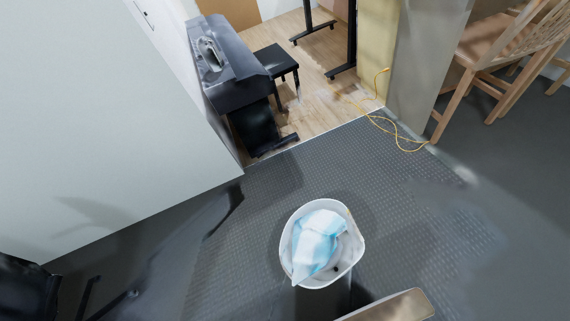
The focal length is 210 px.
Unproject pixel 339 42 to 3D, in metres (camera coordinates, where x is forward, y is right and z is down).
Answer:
(2.661, 0.705, -1.514)

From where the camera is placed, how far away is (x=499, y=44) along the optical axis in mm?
903

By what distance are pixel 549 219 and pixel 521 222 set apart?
0.135 metres

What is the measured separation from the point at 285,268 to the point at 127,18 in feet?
4.131

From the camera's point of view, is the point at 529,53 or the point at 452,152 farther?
the point at 452,152

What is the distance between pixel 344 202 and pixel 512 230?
0.906 metres

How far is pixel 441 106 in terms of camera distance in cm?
172.0

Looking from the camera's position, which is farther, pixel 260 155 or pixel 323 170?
pixel 260 155

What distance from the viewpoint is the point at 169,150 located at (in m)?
1.337

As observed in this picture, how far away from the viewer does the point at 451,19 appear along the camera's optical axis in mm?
994

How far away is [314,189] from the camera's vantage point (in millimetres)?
1533

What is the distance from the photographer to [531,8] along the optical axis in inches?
30.22

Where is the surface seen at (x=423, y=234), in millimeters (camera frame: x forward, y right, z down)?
(1226, 820, 437)

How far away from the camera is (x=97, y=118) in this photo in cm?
105.6

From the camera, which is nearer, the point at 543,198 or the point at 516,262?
the point at 516,262

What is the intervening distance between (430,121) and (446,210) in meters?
0.750

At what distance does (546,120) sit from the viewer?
4.755 feet
